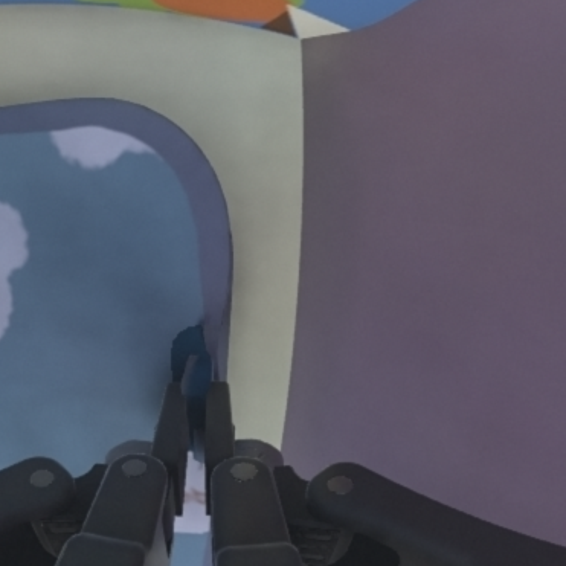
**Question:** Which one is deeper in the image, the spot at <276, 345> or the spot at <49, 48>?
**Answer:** the spot at <276, 345>

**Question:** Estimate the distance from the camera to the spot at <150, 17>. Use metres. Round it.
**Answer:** 0.11 m

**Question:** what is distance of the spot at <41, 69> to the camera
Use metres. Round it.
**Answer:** 0.09 m

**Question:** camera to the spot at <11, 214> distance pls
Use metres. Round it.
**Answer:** 0.08 m

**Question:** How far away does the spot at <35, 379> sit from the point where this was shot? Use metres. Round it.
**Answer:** 0.10 m

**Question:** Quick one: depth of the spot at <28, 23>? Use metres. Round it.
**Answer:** 0.08 m

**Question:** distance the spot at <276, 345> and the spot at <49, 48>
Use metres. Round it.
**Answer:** 0.17 m

